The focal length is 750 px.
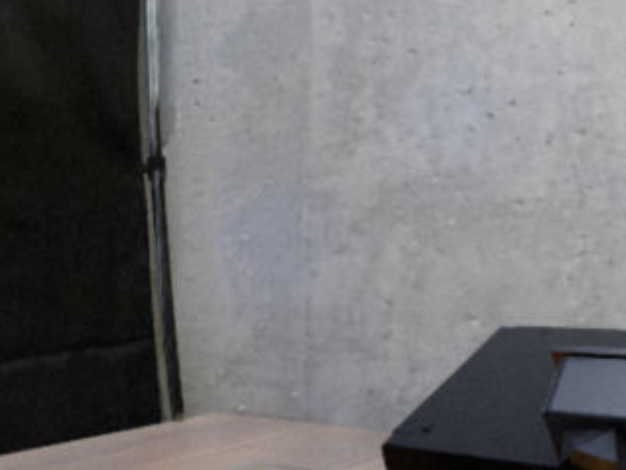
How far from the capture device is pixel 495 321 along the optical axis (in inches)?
32.76

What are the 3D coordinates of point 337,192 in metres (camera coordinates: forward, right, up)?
(0.962, 0.032, 0.055)

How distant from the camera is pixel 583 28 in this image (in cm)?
80.6

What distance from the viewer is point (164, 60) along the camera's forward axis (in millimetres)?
1157

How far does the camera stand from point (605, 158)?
0.781 meters

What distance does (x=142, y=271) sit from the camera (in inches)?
39.77

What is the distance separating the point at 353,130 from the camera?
958 millimetres

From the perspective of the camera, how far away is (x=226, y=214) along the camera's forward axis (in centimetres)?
105.9

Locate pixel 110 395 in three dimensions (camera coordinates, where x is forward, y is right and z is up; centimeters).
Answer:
(94.1, -26.5, -20.4)

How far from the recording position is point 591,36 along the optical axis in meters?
0.800

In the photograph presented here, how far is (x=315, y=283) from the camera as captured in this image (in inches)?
38.08

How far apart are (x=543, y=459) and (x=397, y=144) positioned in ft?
2.507

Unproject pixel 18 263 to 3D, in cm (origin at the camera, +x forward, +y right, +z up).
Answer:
(82.6, -33.9, -2.5)

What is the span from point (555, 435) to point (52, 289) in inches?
31.70

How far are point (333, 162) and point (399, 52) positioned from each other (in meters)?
0.164
